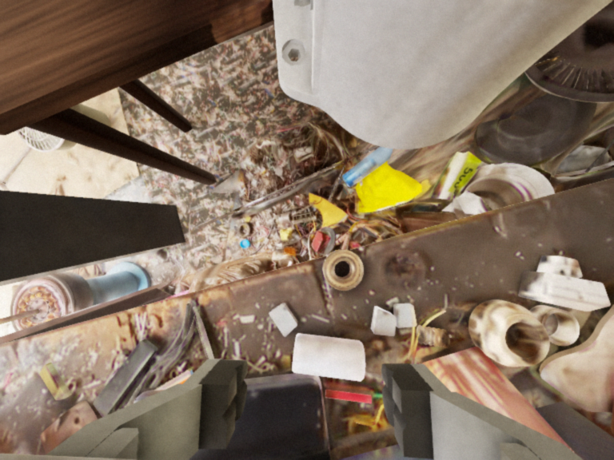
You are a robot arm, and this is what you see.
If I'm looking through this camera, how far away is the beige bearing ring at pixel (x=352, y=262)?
about 174 mm
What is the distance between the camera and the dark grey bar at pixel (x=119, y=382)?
about 179 mm
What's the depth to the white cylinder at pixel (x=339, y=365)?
about 149 mm
